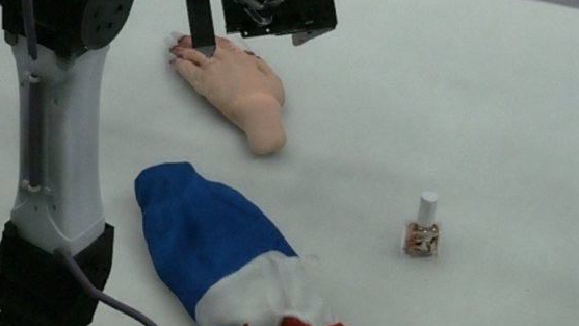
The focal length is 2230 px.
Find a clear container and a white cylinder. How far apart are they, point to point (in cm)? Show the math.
Clear container: pixel (431, 243), depth ≈ 204.0 cm
White cylinder: pixel (430, 204), depth ≈ 201.8 cm
Offset in the image plane ≈ 3.6 cm
Depth offset = 204.0 - 201.8 = 2.2 cm
Distance = √(offset in the image plane² + depth offset²) = √(3.6² + 2.2²) = 4.2 cm
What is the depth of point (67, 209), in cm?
173.8
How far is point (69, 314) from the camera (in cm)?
177.9
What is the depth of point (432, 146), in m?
2.207
